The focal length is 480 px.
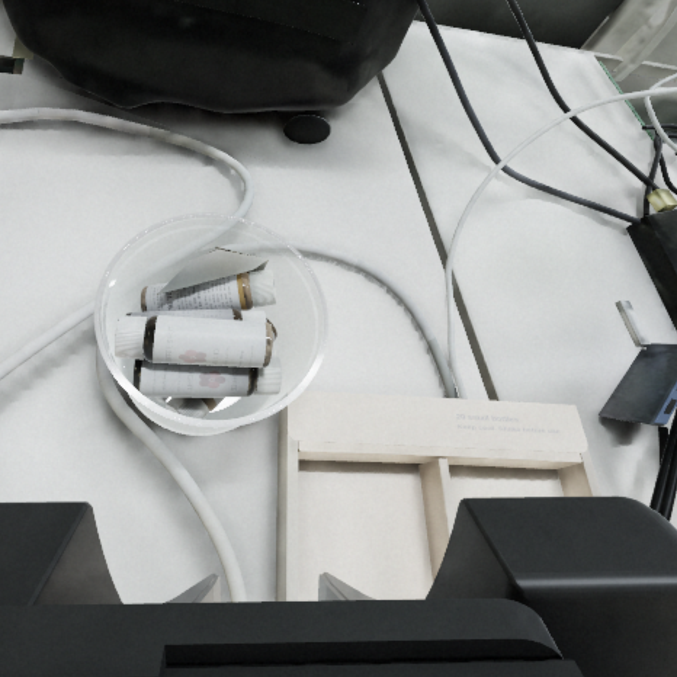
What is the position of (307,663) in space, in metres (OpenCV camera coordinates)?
(-0.003, 0.022, 0.038)

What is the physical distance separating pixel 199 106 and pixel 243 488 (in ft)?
0.95

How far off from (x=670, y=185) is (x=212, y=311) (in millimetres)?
540

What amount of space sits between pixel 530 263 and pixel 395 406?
0.22m

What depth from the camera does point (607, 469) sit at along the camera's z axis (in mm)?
385

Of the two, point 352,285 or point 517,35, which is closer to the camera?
point 352,285

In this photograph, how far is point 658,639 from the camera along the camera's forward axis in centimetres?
4.9

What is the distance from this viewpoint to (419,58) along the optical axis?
1.658 ft

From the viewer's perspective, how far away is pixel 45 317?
0.882ft

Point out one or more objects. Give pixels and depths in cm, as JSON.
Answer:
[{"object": "small dark hub", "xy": [637, 391], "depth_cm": 40.2}, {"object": "small bottle", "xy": [234, 346], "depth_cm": 23.7}]

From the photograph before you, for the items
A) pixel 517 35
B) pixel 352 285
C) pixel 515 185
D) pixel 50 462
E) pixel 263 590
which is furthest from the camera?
pixel 517 35

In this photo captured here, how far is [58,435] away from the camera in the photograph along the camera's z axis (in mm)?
254

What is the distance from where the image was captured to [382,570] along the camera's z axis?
290 mm

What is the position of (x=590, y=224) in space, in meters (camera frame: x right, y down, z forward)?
(0.243, -0.119, 0.491)

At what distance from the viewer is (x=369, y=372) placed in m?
0.34

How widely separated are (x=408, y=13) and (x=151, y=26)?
0.24 m

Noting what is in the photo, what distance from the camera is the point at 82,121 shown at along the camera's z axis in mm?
312

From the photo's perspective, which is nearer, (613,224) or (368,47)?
(368,47)
